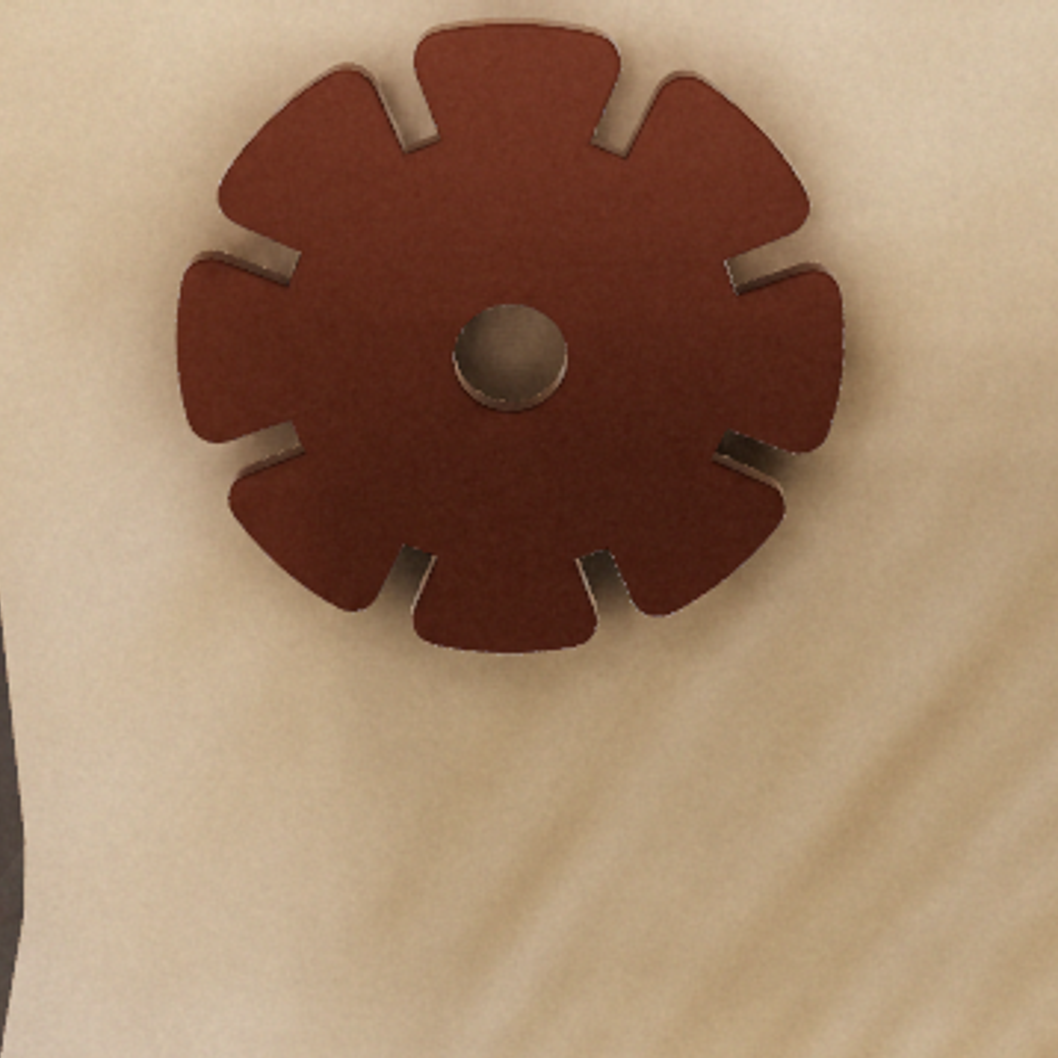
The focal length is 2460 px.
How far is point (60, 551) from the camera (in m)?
0.129
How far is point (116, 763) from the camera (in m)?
0.135
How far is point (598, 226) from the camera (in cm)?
11.8
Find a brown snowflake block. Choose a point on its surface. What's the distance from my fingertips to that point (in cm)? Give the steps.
Where the fingertips would meet: at (595, 718), depth ≈ 9.2 cm
Brown snowflake block: at (675, 317), depth ≈ 12.1 cm
Forward = object depth - fingertip depth = 12.1 - 9.2 = 2.9 cm
Right of the fingertips ≈ 0.5 cm
Down from the fingertips ≈ -1.9 cm
Straight-line distance = sqrt(forward^2 + right^2 + down^2) = sqrt(2.9^2 + 0.5^2 + (-1.9)^2) = 3.5 cm
